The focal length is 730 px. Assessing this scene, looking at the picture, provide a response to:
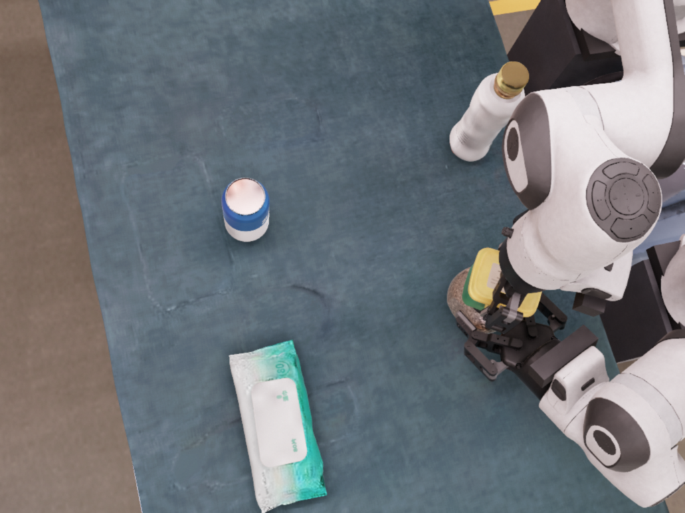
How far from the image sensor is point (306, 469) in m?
0.953

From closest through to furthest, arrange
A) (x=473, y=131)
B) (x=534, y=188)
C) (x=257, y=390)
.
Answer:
(x=534, y=188), (x=257, y=390), (x=473, y=131)

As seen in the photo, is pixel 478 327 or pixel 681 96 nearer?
pixel 681 96

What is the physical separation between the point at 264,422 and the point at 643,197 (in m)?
0.558

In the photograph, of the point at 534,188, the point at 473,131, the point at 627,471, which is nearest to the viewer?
the point at 534,188

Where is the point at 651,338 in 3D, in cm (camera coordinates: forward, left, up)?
(114.7, -48.5, -13.0)

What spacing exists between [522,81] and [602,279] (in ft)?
1.006

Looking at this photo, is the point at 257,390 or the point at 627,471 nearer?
the point at 627,471

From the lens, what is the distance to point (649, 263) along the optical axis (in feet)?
3.705

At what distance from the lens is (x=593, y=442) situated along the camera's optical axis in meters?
0.845

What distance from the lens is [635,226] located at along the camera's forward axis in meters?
0.618

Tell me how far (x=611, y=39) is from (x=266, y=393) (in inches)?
31.12

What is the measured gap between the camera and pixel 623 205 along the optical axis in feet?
2.022

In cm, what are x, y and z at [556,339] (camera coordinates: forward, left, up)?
(96.7, -28.4, -11.0)

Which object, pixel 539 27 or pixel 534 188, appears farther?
pixel 539 27

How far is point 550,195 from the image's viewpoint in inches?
26.32

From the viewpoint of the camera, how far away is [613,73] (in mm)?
1224

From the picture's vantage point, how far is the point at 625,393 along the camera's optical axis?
2.652 feet

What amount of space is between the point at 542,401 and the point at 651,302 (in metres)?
0.314

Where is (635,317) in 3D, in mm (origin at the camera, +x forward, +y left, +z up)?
(1183, -474, -99)

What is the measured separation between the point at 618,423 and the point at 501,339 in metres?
0.218

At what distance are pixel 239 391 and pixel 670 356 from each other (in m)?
0.534

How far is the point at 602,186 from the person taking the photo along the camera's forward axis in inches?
24.19
